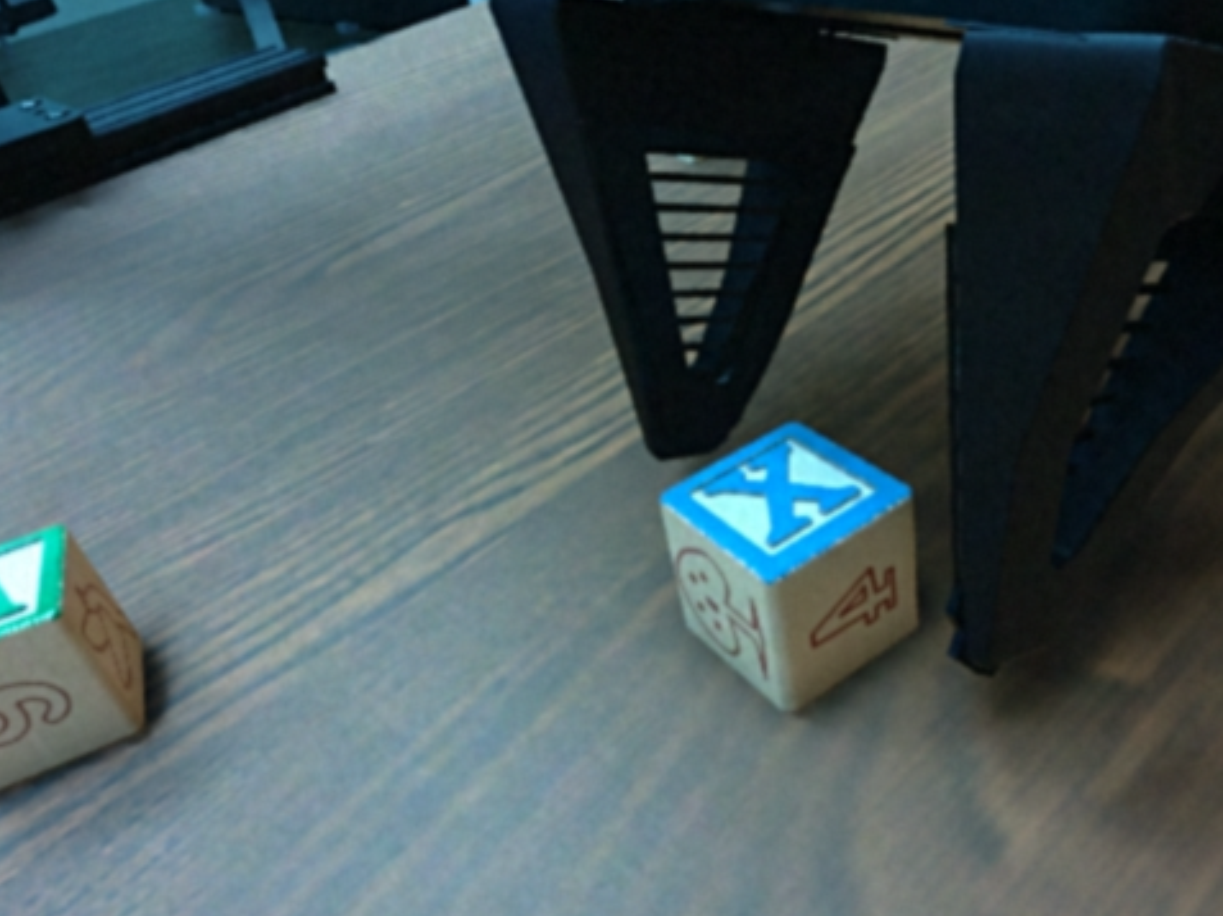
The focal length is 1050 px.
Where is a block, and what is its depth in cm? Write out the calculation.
Location: (788, 537)
Endpoints: (729, 457), (871, 661)
Size in pixels = √((871 - 729)² + (661 - 457)²) = 249 px
Real size ≈ 4.1 cm
Distance = focal length × real size / size in pixels = 1050 × 4.1 / 249 = 17.3 cm
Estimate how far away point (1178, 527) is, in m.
0.190
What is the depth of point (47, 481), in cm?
26.8
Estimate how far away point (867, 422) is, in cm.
23.2
